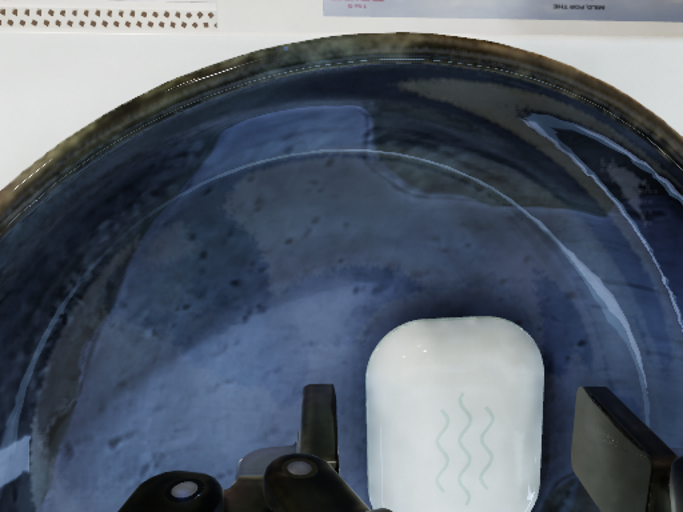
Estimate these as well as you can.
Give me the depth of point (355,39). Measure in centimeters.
Maybe 11 cm.
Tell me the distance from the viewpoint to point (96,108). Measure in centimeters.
About 16 cm from the camera.
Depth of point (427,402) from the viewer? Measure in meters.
0.17 m, roughly.
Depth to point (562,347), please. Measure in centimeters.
It's about 18 cm away.
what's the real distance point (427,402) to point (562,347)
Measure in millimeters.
My estimate is 44 mm.
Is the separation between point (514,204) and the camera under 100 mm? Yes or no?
No
